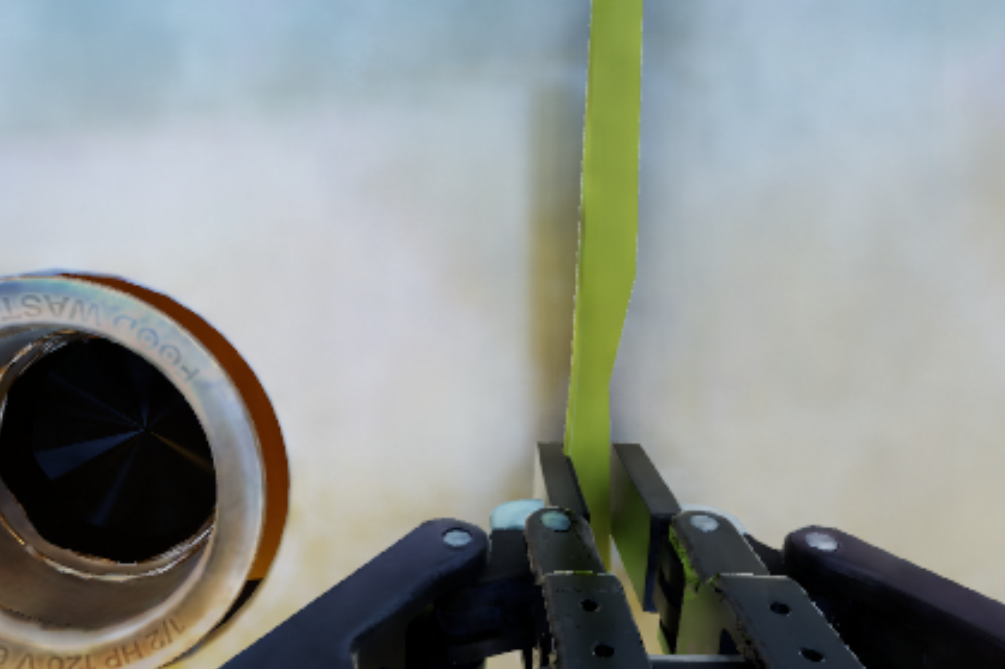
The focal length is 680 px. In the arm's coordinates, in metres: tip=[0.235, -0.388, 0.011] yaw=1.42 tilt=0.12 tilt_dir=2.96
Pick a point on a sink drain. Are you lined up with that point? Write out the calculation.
Sink drain: pixel (27, 454)
Going straight down, the gripper lands at: (574, 464)
Error right in the picture ≈ -0.176 m
Error up in the picture ≈ -0.016 m
Picture right, in the arm's axes = (cos(yaw), sin(yaw)) = (cos(1.42), sin(1.42)) = (0.150, 0.989)
Picture up, in the arm's axes = (-sin(yaw), cos(yaw)) = (-0.989, 0.150)
Move = error right × picture right + error up × picture up = -0.176 × (0.150, 0.989) + (-0.016) × (-0.989, 0.150) = (-0.011, -0.176) m
Target = tip + move = (0.235, -0.388) + (-0.011, -0.176) = (0.224, -0.564) m
Length of the move = √((-0.011)² + (-0.176)²) = 0.176 m
Lined up (within 0.02 m)? 0.176 ≥ 0.02, so no
